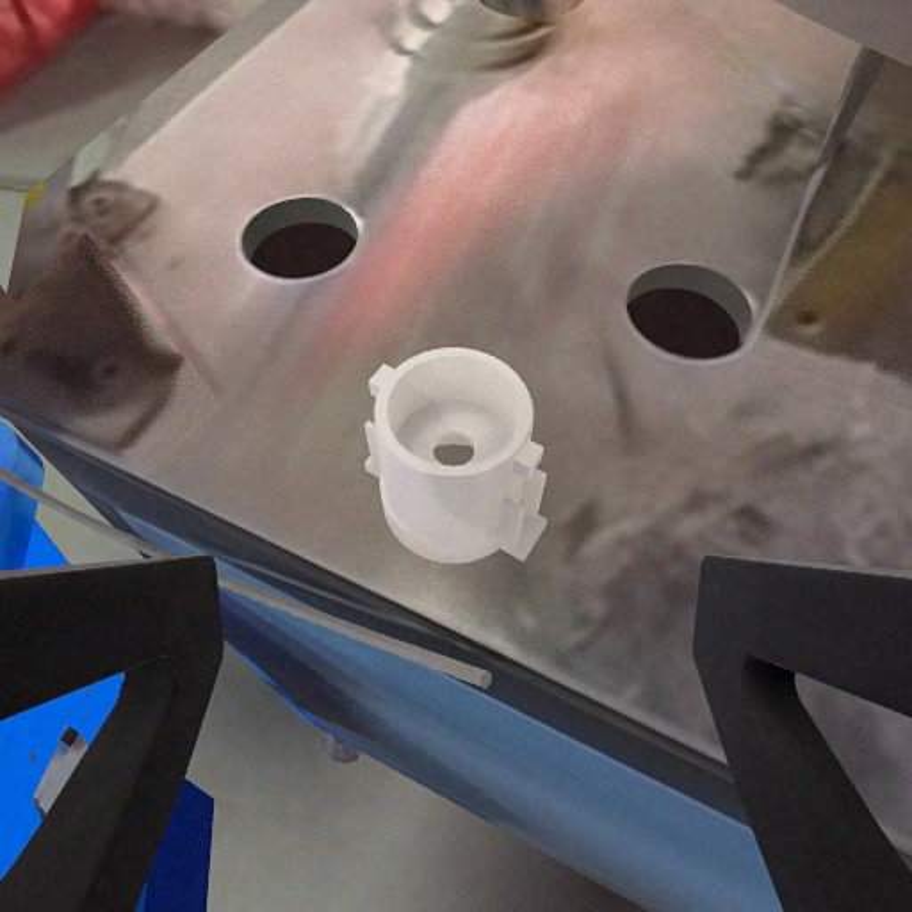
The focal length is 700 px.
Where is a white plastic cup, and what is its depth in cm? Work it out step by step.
Location: (464, 403)
Edges: (456, 347), (456, 562)
Size in the image = 562 - 347 = 215 px
True size ≈ 5.3 cm
Depth = focal length × true size / size in the image = 700 × 5.3 / 215 = 17.3 cm
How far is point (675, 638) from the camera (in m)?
0.17
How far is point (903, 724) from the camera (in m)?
0.16
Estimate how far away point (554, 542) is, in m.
0.18
